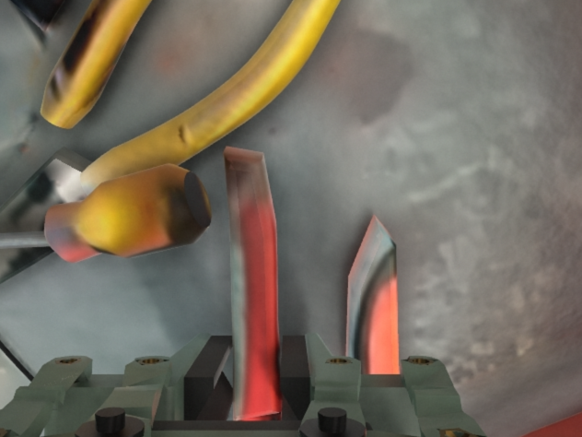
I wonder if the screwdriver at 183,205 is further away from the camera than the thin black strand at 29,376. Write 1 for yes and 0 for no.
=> 0
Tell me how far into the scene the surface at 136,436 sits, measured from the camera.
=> Around 8.6 cm.
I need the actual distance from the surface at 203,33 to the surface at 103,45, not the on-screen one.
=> Around 3.0 cm.
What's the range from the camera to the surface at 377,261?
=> Around 18.1 cm.
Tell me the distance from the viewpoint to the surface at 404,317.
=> Around 20.1 cm.
